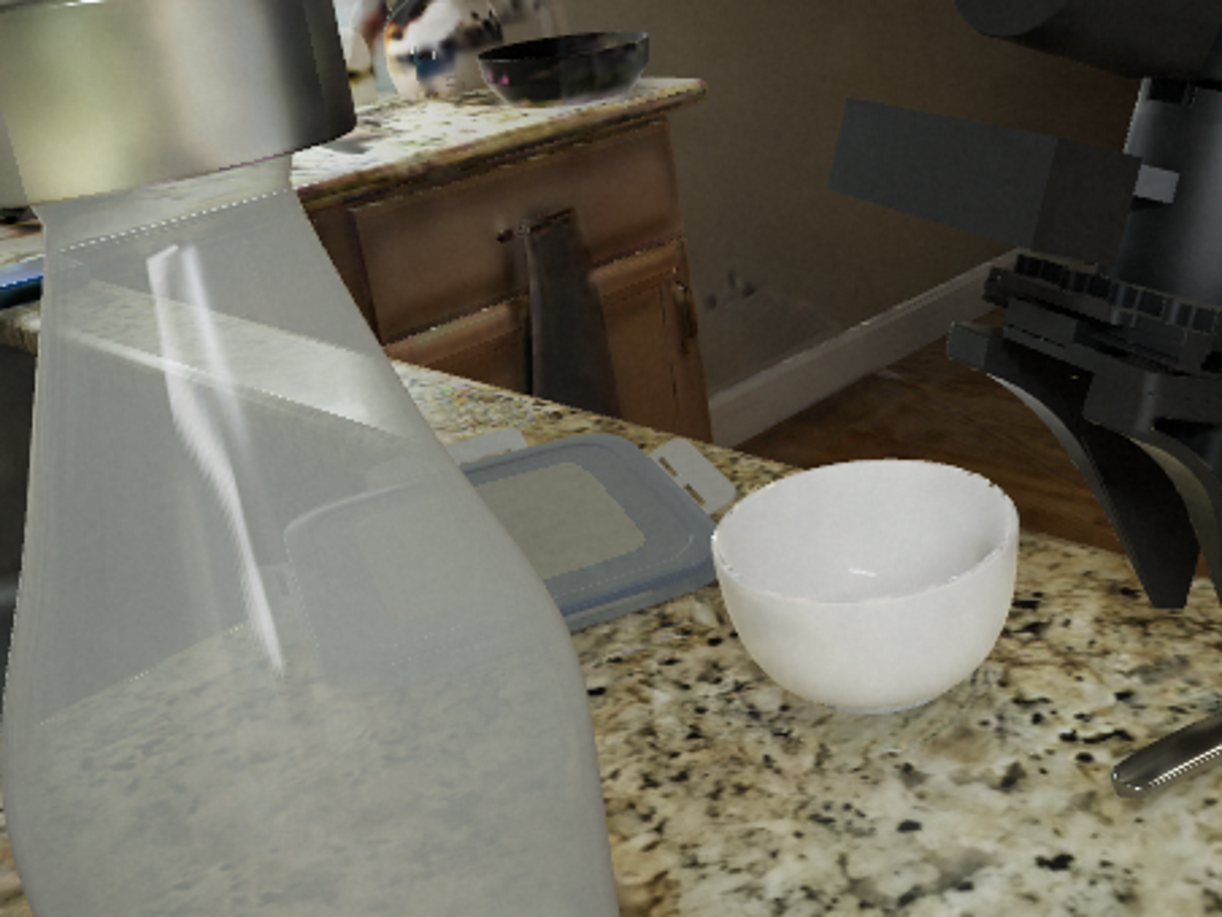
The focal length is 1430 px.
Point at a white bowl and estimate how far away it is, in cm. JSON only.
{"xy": [904, 547], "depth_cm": 55.1}
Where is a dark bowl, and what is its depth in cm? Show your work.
Position in the image: (506, 71)
Edges: (486, 81), (648, 58)
Apparent span = √((648 − 486)² + (81 − 58)²) = 164 px
Physical span ≈ 20.8 cm
Depth = focal length × physical span ÷ apparent span = 1430 × 20.8 ÷ 164 = 181.4 cm
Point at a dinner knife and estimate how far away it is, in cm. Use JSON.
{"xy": [1155, 761], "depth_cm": 43.7}
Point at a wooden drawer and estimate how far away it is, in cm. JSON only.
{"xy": [460, 261], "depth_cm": 170.2}
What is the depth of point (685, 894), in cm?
41.6
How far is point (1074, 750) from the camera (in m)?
0.46
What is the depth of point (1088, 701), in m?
0.48
